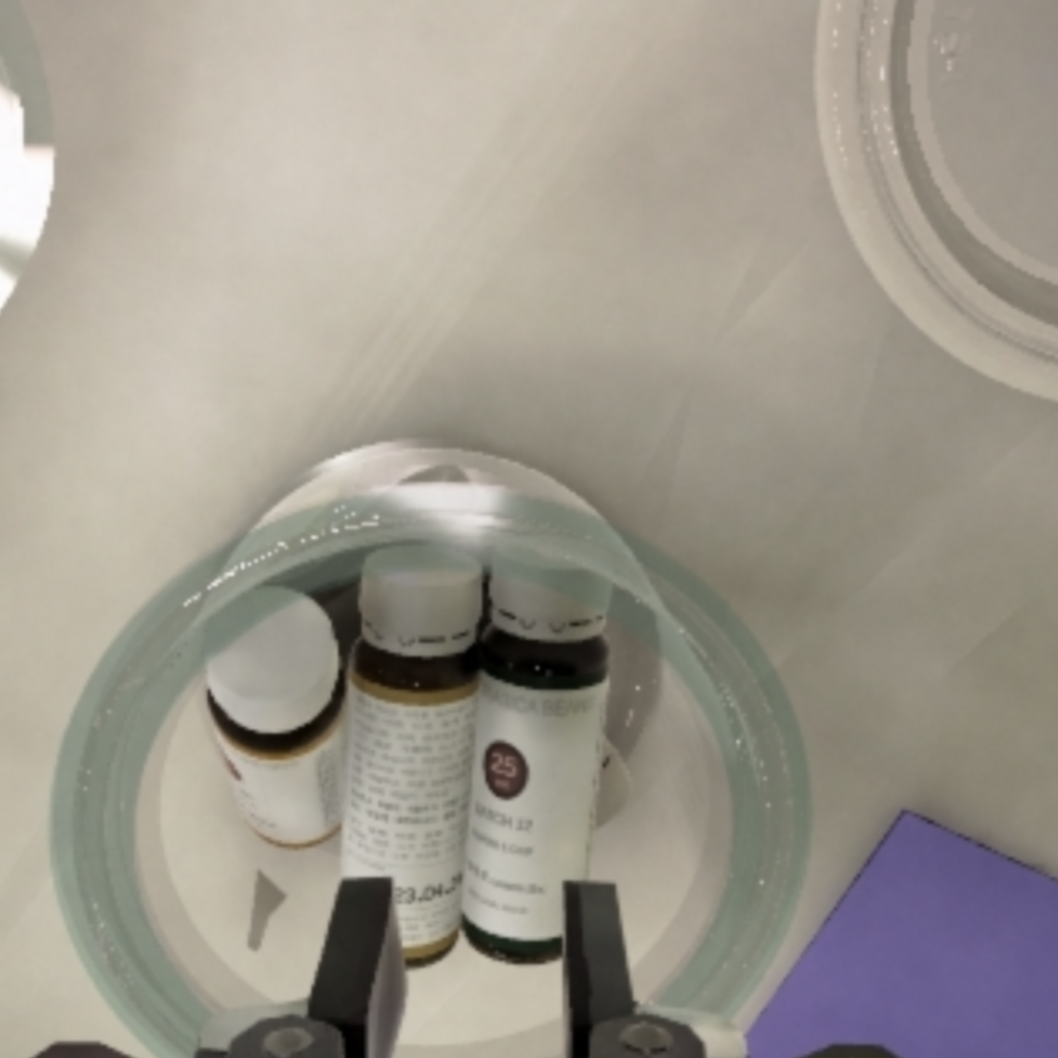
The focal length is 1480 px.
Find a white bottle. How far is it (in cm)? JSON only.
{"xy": [423, 708], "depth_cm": 25.9}
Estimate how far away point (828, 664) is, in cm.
31.5
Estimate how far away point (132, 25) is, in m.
0.26
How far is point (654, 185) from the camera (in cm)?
27.8
